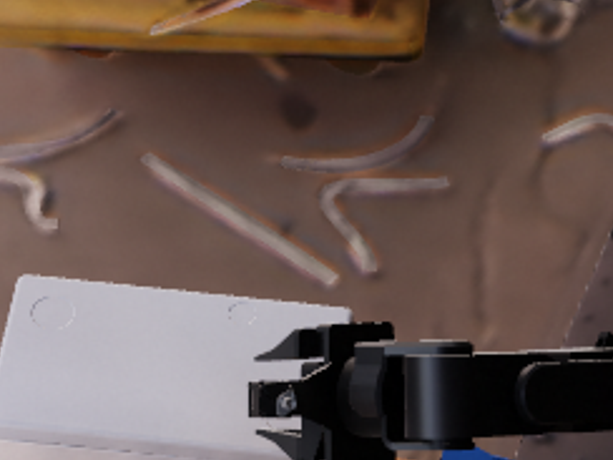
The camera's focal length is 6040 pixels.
The distance from the camera to pixel [287, 345] is 13.9 ft.
The distance separating pixel [184, 348] and pixel [265, 453] is roughly 0.4 ft.
Of pixel [33, 323] and pixel [604, 247], the one farther from the camera is pixel [604, 247].
Measured from the camera, pixel [86, 360] is 14.7 ft away.
